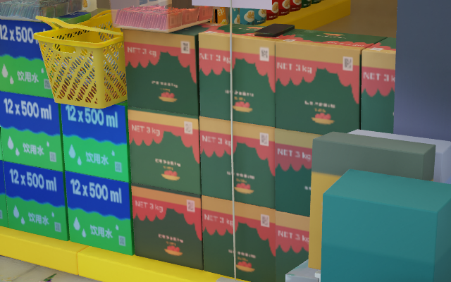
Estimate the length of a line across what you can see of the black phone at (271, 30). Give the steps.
True span ≈ 11.4 cm
Edges: (258, 30), (292, 30)
Span in the image = 292 - 258 = 34 px
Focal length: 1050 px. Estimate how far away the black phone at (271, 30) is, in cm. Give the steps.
Distance from the camera = focal length · true span / span in the image = 1050 · 11.4 / 34 = 352.1 cm
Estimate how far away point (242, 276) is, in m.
3.485
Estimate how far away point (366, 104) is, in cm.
306.7
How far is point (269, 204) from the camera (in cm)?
335.5
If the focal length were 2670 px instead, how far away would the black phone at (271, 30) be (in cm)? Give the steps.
Distance from the camera = focal length · true span / span in the image = 2670 · 11.4 / 34 = 895.2 cm
